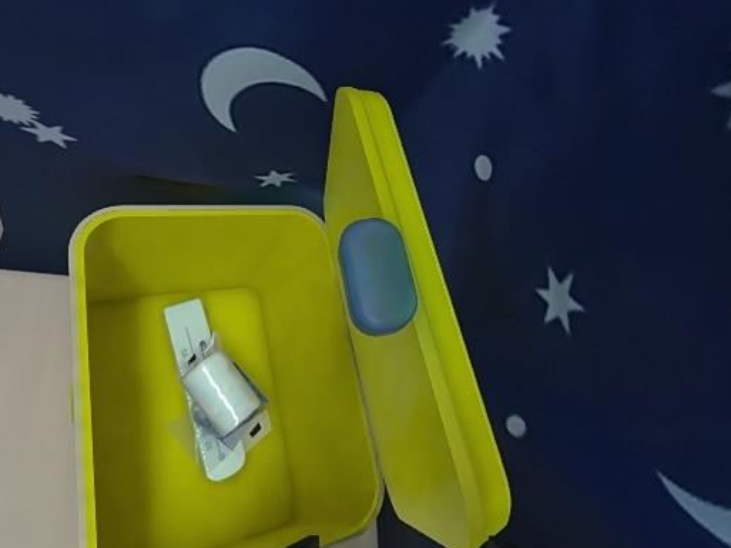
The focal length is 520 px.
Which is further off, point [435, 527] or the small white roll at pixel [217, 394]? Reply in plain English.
The small white roll at pixel [217, 394] is further away.
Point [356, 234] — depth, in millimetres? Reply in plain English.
206 millimeters or so.
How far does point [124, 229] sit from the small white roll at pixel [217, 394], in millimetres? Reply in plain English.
Somewhere around 133 millimeters.
